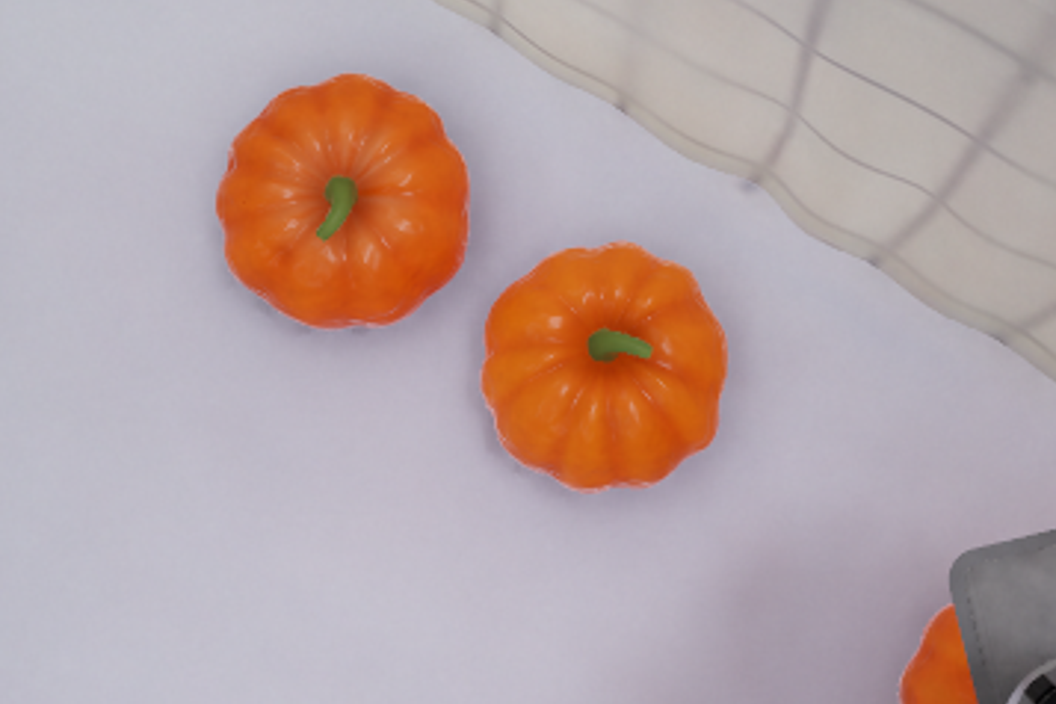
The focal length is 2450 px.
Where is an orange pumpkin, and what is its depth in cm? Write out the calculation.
Position in the image: (332, 167)
Opposite edges: (216, 202), (470, 202)
Size in the image = 470 − 216 = 254 px
True size ≈ 8.3 cm
Distance from the camera = focal length × true size / size in the image = 2450 × 8.3 / 254 = 80.1 cm
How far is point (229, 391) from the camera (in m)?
0.838
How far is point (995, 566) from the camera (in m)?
0.571
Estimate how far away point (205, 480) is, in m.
0.833
